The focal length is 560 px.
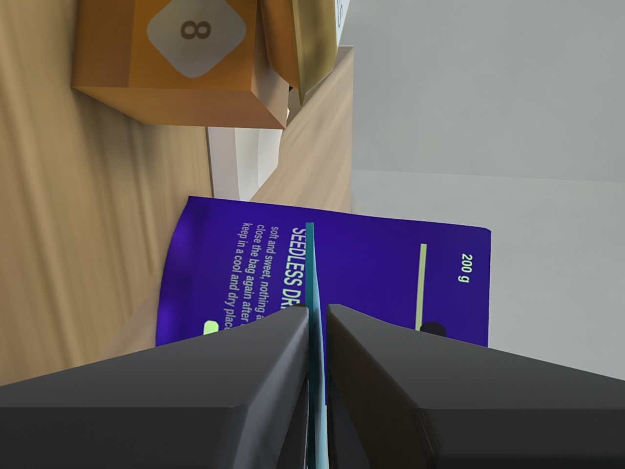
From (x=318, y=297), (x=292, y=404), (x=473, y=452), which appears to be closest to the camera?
(x=473, y=452)

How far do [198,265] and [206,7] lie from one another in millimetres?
161

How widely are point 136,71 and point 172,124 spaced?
69mm

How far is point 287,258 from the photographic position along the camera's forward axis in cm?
35.2

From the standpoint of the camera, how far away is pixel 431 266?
35.5 centimetres

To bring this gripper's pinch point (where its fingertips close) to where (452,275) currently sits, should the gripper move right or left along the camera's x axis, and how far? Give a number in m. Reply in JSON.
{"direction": "right", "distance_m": 0.088}

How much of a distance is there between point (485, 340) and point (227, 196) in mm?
221

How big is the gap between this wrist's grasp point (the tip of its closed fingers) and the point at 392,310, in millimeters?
245

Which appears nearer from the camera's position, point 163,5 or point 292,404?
point 292,404

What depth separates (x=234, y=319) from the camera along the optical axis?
1.102 ft

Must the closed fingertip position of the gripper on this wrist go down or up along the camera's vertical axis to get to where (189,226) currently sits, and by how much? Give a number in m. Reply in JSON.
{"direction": "up", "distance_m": 0.024}

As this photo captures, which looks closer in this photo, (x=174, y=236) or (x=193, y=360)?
(x=193, y=360)

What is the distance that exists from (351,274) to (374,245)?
2.5 centimetres

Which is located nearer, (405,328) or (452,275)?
(405,328)

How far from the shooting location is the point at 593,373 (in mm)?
42

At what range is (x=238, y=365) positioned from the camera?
0.147 ft

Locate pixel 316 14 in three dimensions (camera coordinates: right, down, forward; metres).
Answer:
(0.002, -0.086, 0.218)

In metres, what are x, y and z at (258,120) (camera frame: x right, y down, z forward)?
(-0.027, -0.055, 0.273)

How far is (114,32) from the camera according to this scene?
231 millimetres

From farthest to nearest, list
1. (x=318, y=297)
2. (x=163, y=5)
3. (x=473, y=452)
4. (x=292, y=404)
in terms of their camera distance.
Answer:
(x=163, y=5) → (x=318, y=297) → (x=292, y=404) → (x=473, y=452)

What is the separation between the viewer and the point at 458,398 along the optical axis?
3.4 centimetres

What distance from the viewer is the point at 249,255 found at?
34.8 centimetres

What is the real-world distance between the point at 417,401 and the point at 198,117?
0.258 m

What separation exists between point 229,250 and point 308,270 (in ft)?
0.837

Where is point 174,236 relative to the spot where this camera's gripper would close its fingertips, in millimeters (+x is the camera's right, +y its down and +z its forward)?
(-87, -19, 237)

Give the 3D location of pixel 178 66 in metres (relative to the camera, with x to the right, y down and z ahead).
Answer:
(-0.054, -0.068, 0.226)

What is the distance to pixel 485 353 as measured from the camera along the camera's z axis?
5.0cm
